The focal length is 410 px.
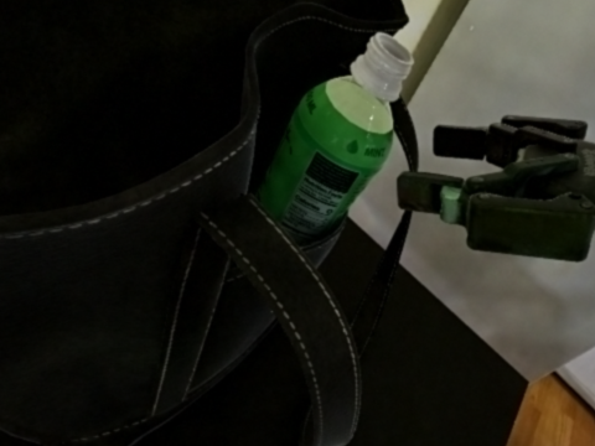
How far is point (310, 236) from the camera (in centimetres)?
30.9

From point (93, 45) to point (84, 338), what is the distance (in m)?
0.197

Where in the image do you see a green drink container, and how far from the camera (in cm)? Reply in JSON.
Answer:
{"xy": [321, 138], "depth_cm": 25.4}

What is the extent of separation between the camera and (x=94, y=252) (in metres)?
0.186

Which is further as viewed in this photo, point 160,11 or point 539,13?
point 539,13

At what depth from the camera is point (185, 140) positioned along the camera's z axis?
44.2 cm

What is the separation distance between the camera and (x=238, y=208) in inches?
7.81

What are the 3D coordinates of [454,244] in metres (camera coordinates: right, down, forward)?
(0.416, 0.060, 0.979)

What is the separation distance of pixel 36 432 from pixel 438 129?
343 millimetres

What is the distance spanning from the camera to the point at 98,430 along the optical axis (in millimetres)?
346

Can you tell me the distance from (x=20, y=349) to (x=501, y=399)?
0.514 m

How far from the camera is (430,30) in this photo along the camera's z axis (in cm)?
89.0

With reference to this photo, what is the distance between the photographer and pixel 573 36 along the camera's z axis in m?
0.662

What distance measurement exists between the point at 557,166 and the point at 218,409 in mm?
363

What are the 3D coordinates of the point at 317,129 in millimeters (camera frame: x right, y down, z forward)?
(20, -52, 254)

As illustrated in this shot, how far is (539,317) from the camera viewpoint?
0.876 meters
